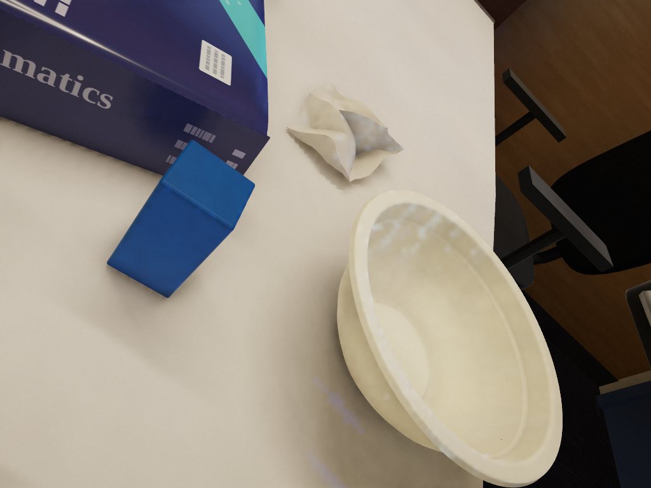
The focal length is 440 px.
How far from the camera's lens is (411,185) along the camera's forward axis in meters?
0.400

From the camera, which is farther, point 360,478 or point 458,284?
point 458,284

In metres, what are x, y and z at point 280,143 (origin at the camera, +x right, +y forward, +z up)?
(-0.032, 0.304, 0.070)

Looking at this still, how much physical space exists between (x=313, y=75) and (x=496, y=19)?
46.25 inches

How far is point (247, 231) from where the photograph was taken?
9.56 inches

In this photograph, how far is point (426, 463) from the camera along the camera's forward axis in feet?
0.786

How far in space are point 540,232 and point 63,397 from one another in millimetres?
1976

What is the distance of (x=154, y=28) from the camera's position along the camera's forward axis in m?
0.204

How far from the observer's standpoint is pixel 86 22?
179mm

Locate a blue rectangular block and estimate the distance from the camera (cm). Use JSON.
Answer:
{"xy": [204, 187], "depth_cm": 15.6}

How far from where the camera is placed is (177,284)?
183mm

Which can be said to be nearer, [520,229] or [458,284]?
[458,284]

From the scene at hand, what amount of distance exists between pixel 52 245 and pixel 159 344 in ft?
0.187

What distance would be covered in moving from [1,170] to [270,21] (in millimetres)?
283

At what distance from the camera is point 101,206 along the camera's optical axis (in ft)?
0.640

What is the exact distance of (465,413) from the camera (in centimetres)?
25.4

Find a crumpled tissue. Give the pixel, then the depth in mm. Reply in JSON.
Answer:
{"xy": [342, 122], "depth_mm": 332}

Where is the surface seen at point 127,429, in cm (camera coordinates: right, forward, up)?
(-7.1, 15.7, -6.6)

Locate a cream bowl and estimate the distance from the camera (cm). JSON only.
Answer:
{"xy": [426, 287], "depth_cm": 29.5}

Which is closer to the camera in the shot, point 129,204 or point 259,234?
point 129,204
